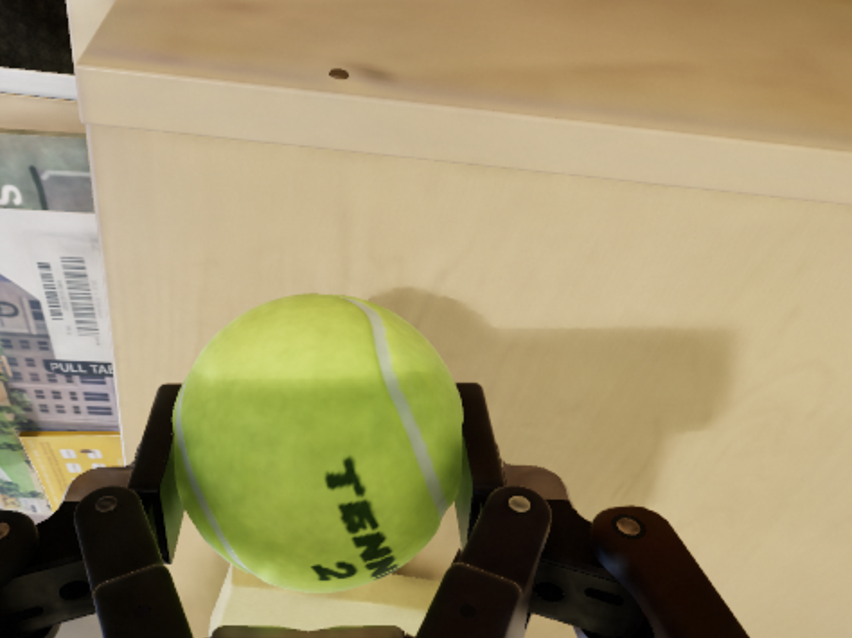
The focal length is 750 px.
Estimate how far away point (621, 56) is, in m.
0.263
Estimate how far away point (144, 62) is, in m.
0.212
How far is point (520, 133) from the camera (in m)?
0.221
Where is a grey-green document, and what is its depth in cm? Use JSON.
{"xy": [58, 166], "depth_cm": 26.6}
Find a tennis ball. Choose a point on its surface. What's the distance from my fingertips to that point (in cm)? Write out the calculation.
Where the fingertips would meet: at (321, 399), depth: about 18.6 cm
Tennis ball: at (340, 423), depth: about 13.9 cm
Ahead = object depth - fingertip depth = 13.9 - 18.6 = -4.7 cm
Right of the fingertips: about 0.5 cm
Down from the fingertips: about 0.1 cm
Straight-line distance = sqrt(ahead^2 + right^2 + down^2) = sqrt((-4.7)^2 + 0.5^2 + 0.1^2) = 4.7 cm
